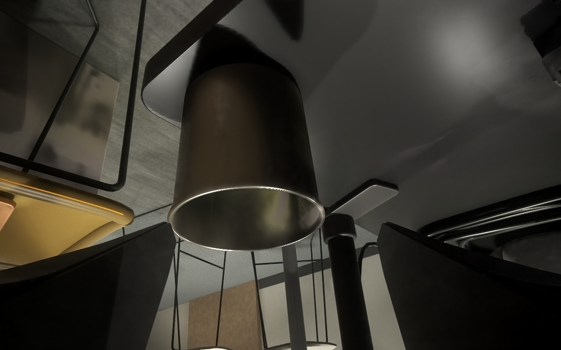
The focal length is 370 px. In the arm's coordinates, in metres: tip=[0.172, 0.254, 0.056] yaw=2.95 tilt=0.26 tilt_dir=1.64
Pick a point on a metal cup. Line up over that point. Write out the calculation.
Metal cup: at (260, 154)
Where the gripper would land: (265, 73)
Gap right in the image ~ -0.005 m
Gap up in the image ~ 0.008 m, after correcting for the viewing angle (in raw pixels, the point is below the landing spot)
Image right, in the arm's axes = (cos(yaw), sin(yaw)) = (cos(2.95), sin(2.95)) = (-0.982, 0.190)
Image up, in the arm's axes = (-sin(yaw), cos(yaw)) = (-0.190, -0.982)
Move = gap right * image right + gap up * image up = -0.005 * (-0.982, 0.190) + 0.008 * (-0.190, -0.982) = (0.003, -0.009) m
New position = tip + move = (0.172, 0.254) + (0.003, -0.009) = (0.175, 0.245) m
Length of the move = sqrt(0.003**2 + (-0.009)**2) = 0.009 m
Lined up already (within 0.02 m)? 0.009 < 0.02, so yes
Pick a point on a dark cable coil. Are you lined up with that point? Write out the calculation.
Dark cable coil: at (484, 218)
Where the gripper would land: (265, 73)
Gap right in the image ~ 0.186 m
Gap up in the image ~ -0.176 m
Image right, in the arm's axes = (cos(yaw), sin(yaw)) = (cos(2.95), sin(2.95)) = (-0.982, 0.190)
Image up, in the arm's axes = (-sin(yaw), cos(yaw)) = (-0.190, -0.982)
Move = gap right * image right + gap up * image up = 0.186 * (-0.982, 0.190) + (-0.176) * (-0.190, -0.982) = (-0.149, 0.208) m
New position = tip + move = (0.172, 0.254) + (-0.149, 0.208) = (0.023, 0.462) m
Length of the move = sqrt((-0.149)**2 + 0.208**2) = 0.256 m
Lined up (within 0.02 m)? 0.256 >= 0.02, so no
